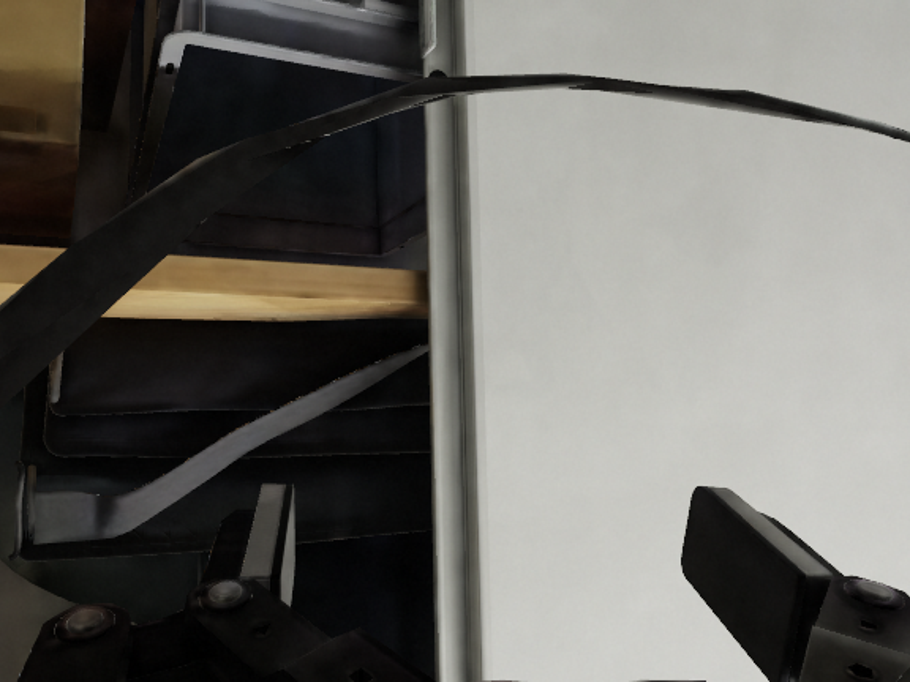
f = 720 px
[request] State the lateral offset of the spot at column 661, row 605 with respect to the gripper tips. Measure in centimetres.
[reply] 19.0 centimetres right.
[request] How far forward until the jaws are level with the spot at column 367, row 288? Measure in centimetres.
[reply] About 32.9 centimetres.
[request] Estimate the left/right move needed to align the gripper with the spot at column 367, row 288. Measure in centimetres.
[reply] 1.5 centimetres left.
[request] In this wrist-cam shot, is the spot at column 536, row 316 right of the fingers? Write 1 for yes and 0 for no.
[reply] 1
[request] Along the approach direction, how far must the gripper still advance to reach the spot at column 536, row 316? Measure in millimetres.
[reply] About 326 millimetres.
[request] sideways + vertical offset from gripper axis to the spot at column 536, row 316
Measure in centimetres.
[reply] 10.0 centimetres right, 2.7 centimetres down.
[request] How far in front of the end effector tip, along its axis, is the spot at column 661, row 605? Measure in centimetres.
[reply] About 28.6 centimetres.
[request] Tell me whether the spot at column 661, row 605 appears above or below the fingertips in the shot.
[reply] Below.
